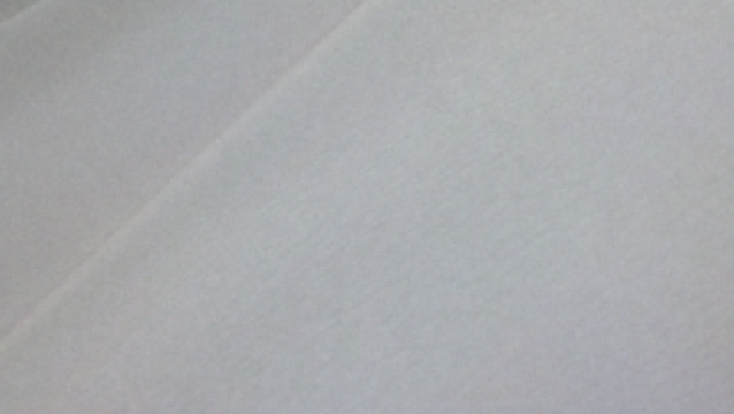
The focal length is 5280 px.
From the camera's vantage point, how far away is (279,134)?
0.445 m

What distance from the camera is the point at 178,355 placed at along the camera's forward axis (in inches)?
14.89

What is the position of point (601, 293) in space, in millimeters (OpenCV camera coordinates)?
(15, 5, 326)

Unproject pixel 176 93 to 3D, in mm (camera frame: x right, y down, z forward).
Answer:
(-20, -12, 539)

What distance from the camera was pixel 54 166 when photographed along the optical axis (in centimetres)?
55.6

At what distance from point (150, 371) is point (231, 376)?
0.057ft

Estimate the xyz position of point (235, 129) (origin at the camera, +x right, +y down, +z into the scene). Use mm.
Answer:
(-12, -7, 467)

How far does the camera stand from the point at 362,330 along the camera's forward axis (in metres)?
0.352

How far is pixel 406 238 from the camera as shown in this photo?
0.367m

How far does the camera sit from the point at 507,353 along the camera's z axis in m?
0.328

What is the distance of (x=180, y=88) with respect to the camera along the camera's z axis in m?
0.541

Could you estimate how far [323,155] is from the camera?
0.419m

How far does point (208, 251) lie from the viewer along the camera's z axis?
1.342ft
